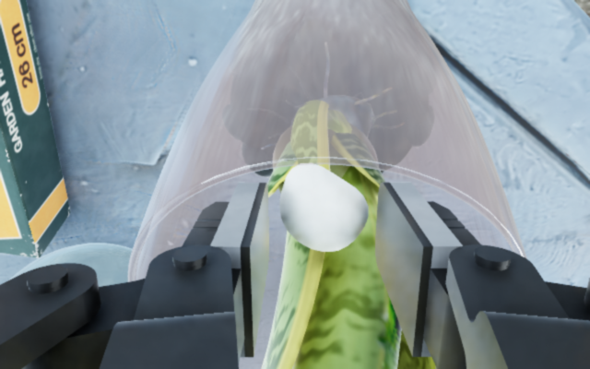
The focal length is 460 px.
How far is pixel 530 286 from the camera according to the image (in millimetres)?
62

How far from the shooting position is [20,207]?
0.981ft

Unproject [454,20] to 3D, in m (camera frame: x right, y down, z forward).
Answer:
(0.091, -0.093, 0.259)

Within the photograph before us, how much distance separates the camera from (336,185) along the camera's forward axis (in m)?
0.107

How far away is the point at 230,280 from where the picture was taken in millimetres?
63

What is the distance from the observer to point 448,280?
0.226 feet

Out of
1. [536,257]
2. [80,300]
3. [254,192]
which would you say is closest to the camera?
[80,300]

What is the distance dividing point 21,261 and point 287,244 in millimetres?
373

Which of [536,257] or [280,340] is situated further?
[536,257]

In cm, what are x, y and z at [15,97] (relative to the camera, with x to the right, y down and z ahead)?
(-16.3, -5.1, 26.7)

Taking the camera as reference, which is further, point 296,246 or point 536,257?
point 536,257

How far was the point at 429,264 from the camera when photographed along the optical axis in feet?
0.251

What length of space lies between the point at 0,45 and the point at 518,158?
0.323 metres

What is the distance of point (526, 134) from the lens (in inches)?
11.86

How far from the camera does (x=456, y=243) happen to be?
0.251 ft

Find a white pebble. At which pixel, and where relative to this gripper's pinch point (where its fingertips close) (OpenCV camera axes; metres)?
(321,204), offset (-0.001, -0.006, -0.003)

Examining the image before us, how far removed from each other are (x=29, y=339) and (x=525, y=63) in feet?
0.951

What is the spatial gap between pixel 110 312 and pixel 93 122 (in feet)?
0.933
